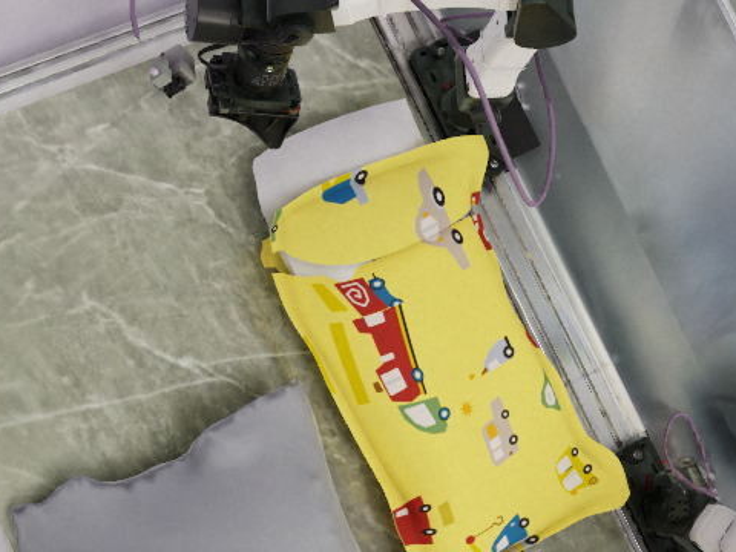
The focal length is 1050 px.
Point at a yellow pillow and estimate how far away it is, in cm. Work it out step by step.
Pixel: (517, 476)
Opposite edges: (336, 403), (522, 324)
Size in pixels = sqrt((522 - 336)^2 + (403 - 324)^2) = 202 px
Real size ≈ 25.8 cm
Distance = focal length * real size / size in pixels = 1050 * 25.8 / 202 = 134.1 cm
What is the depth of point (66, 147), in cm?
128.1
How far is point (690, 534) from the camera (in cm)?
127.1
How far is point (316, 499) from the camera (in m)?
1.176
